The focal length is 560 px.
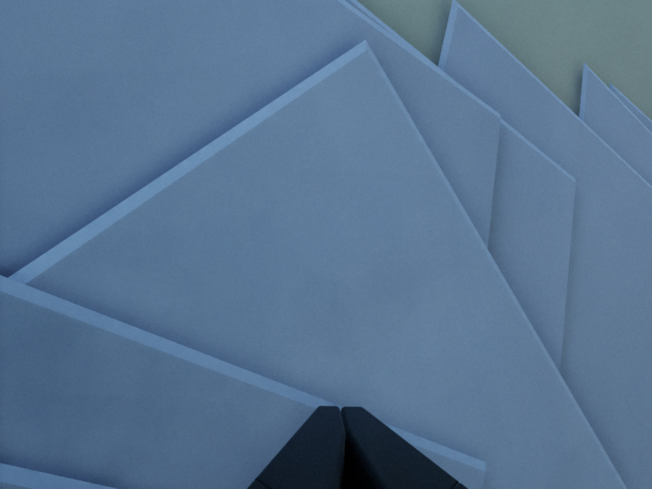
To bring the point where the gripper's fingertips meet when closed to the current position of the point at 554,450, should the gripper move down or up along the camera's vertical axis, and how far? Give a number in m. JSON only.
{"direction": "down", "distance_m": 0.038}

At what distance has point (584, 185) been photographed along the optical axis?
0.256 meters

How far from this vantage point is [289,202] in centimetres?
14.8

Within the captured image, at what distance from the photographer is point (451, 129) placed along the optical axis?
7.80 inches

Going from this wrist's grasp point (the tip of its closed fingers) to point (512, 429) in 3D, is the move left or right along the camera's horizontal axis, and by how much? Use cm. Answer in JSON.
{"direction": "right", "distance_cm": 6.1}

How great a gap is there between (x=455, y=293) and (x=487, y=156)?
59 millimetres

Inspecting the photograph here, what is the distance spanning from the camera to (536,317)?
21.4 centimetres

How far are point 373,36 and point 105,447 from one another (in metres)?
0.143

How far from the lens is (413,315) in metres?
0.168

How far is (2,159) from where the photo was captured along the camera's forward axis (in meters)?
0.112

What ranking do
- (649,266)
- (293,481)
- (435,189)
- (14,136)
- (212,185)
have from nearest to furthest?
(293,481) → (14,136) → (212,185) → (435,189) → (649,266)

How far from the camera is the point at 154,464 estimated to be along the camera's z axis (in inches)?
4.54

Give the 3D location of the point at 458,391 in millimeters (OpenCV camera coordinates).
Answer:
(42, 46, 175)

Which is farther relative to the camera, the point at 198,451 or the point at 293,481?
the point at 198,451

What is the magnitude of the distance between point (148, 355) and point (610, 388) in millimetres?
206

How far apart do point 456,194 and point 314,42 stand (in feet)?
0.232

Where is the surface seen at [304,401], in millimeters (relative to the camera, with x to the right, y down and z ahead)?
(-5, 39, 139)

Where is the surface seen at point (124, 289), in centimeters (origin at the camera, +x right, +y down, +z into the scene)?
(-4.3, 1.0, 11.9)

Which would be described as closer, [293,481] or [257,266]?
[293,481]

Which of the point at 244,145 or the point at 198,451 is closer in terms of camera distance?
the point at 198,451

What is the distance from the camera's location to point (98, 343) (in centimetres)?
11.2

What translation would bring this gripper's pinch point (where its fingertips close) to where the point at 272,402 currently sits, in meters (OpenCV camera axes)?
(-0.015, 0.002, 0.027)

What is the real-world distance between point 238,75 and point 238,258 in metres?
0.050

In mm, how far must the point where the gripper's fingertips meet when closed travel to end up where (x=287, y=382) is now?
35

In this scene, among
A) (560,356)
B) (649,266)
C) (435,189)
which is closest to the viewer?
(435,189)

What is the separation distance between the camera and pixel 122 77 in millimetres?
130

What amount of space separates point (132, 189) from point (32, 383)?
4.6 cm
